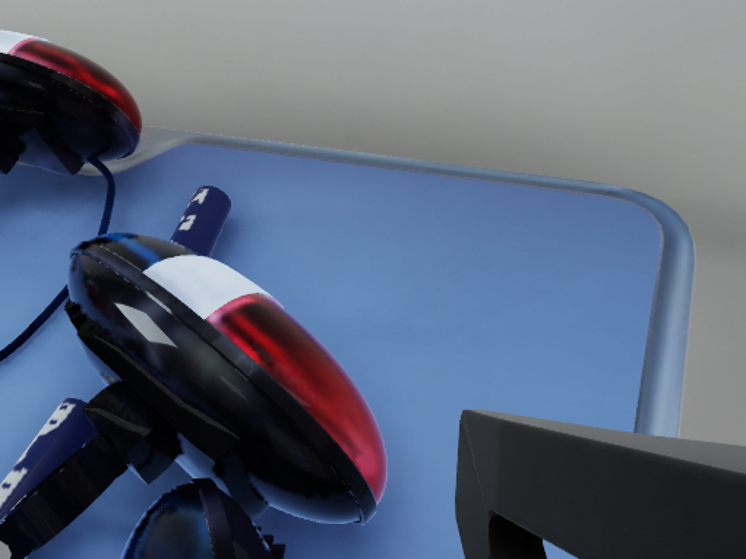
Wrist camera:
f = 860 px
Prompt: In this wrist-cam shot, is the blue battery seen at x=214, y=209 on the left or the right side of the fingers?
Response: Left

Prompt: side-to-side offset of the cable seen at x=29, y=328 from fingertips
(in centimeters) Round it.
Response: Left by 7 centimeters

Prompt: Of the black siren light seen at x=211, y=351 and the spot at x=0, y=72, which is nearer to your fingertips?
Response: The black siren light seen at x=211, y=351

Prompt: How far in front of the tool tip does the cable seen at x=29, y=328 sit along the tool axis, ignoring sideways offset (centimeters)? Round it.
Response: Around 15 centimeters

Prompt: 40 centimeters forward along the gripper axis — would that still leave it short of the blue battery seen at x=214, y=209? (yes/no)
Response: No

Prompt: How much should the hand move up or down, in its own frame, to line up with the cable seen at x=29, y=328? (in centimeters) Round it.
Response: Down by 4 centimeters

